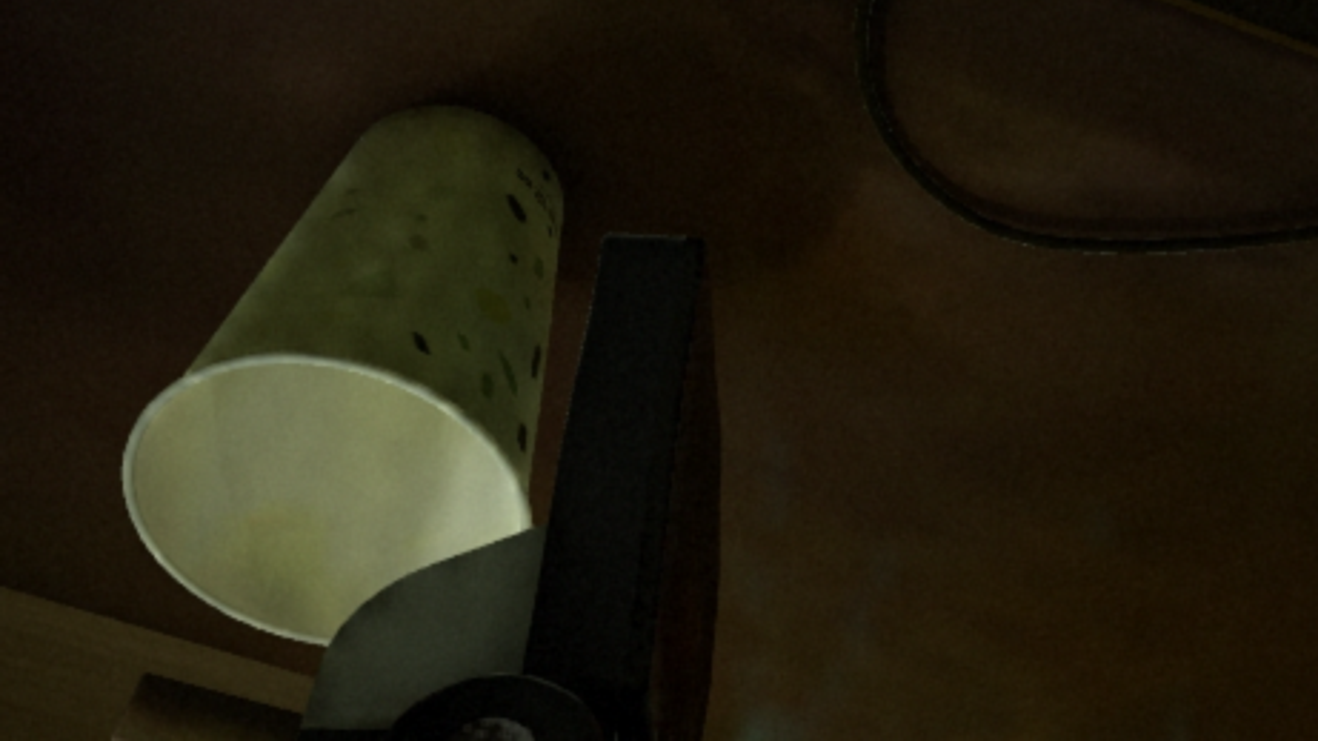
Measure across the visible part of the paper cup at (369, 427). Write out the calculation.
Actual size: about 12.9 cm
Edge pixels: (224, 611), (560, 187)
Apparent size = sqrt((560 - 224)^2 + (611 - 187)^2) = 541 px
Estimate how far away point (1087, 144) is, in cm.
52.6
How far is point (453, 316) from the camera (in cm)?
46.0
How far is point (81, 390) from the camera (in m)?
0.601
